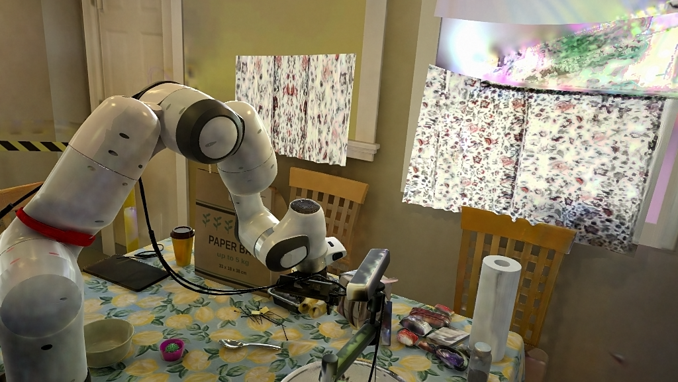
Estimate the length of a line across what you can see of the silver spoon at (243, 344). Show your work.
Actual size ≈ 15.9 cm
Edge pixels: (219, 343), (278, 346)
Apparent size = sqrt((278 - 219)^2 + (346 - 343)^2) = 59 px
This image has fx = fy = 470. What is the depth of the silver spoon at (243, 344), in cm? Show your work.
Depth = focal length * actual size / apparent size = 470 * 15.9 / 59 = 126.7 cm
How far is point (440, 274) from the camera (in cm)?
216.2
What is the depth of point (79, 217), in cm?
68.5
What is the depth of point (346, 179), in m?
2.226
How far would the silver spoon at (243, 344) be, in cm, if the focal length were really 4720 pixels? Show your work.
Depth = focal length * actual size / apparent size = 4720 * 15.9 / 59 = 1272.0 cm
